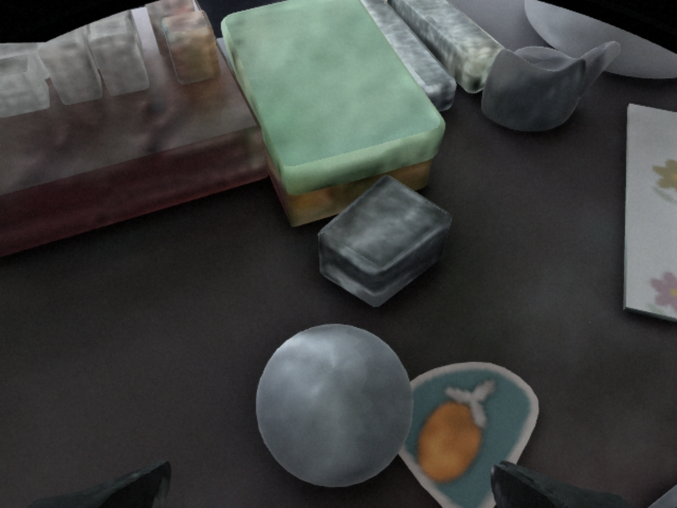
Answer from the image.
> you need to point at the small grey block located at (365, 235) - up or down in your camera picture?
up
> L/R offset to the small grey block located at (365, 235) from the tips?
0.5 inches to the right
> the small grey container less than 5 inches from the end effector fingertips
no
> what's the forward distance to the small grey block located at (365, 235) from the fingertips along the gripper's axis
4.2 inches
> Sideways move to line up with the surface at (51, 252), please.
5.6 inches to the left
